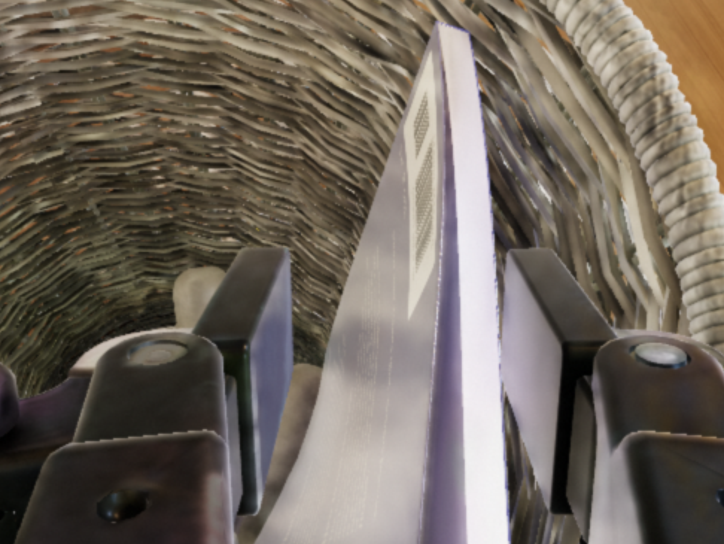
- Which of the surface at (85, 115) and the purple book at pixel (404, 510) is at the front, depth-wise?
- the purple book at pixel (404, 510)
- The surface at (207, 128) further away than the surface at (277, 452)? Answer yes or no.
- no
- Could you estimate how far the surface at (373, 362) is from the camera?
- about 226 mm
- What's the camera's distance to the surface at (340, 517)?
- about 227 mm
